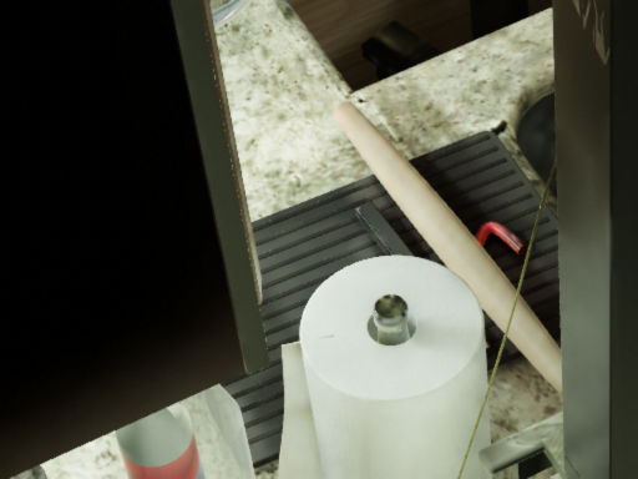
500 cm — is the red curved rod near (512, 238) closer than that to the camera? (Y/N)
Y
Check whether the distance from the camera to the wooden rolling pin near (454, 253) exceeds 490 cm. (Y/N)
N
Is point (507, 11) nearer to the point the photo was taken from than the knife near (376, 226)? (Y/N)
N
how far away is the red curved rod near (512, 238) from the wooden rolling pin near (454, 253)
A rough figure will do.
roughly 8 cm
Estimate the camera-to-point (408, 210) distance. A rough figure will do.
roughly 231 cm
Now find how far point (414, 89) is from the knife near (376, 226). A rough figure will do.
roughly 23 cm
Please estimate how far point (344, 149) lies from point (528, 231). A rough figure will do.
roughly 24 cm
